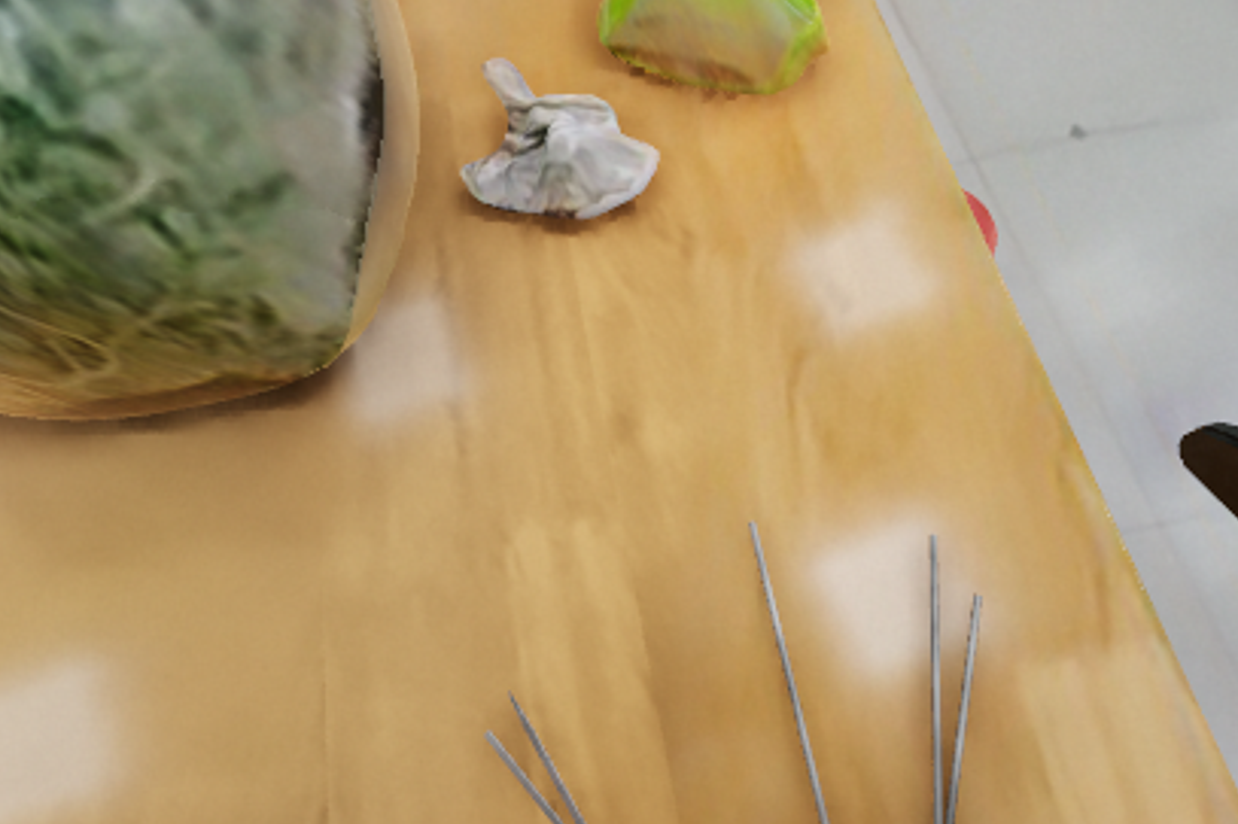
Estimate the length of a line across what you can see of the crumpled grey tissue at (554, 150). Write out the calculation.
Physical size ≈ 5.5 cm
Endpoints: (528, 215), (578, 94)
Apparent size = √((578 − 528)² + (215 − 94)²) = 131 px
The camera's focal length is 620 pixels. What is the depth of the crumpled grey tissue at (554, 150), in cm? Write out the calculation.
Distance = focal length × physical size / apparent size = 620 × 5.5 / 131 = 26.0 cm
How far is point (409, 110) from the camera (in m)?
0.232
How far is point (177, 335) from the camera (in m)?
0.181
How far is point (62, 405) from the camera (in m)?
0.216
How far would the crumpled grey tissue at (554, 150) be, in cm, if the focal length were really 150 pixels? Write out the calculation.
Distance = focal length × physical size / apparent size = 150 × 5.5 / 131 = 6.3 cm
